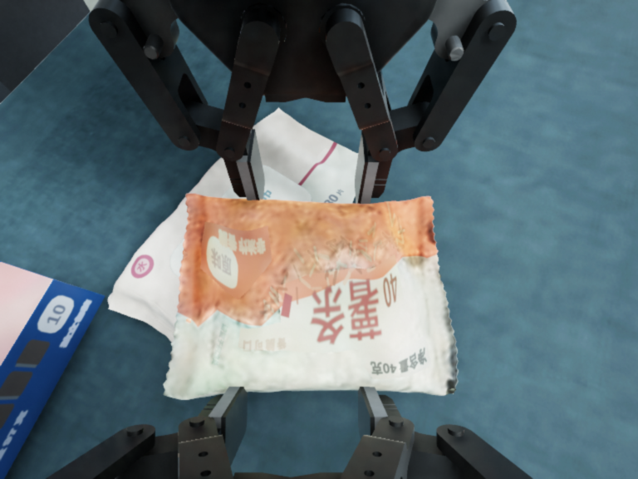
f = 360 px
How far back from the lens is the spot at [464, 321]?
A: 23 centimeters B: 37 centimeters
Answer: A
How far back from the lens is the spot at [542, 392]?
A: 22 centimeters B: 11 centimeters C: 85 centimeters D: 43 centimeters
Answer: A
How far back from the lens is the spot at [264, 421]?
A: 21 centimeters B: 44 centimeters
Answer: A
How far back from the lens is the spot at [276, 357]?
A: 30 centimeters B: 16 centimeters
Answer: B
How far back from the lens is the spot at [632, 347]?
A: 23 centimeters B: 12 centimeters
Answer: A
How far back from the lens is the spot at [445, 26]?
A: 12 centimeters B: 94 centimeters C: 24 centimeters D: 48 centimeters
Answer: A
